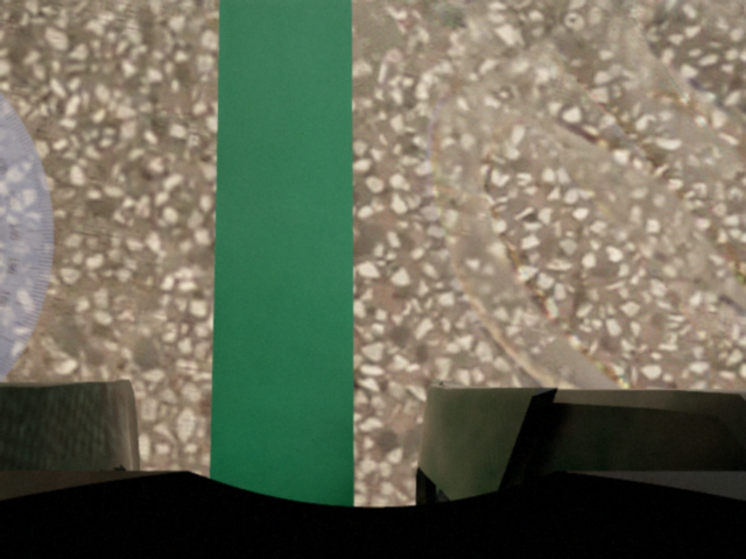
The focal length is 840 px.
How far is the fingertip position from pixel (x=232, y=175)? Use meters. Pixel (x=232, y=175) is 0.031m away.
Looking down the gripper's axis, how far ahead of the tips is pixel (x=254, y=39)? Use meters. Roughly 0.014m.
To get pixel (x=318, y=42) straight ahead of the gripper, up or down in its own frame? It's up in the gripper's frame.
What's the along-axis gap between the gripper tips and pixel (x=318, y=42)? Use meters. About 0.015m.
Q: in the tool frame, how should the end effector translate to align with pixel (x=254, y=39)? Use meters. Shift 0.003m left and 0.045m up.
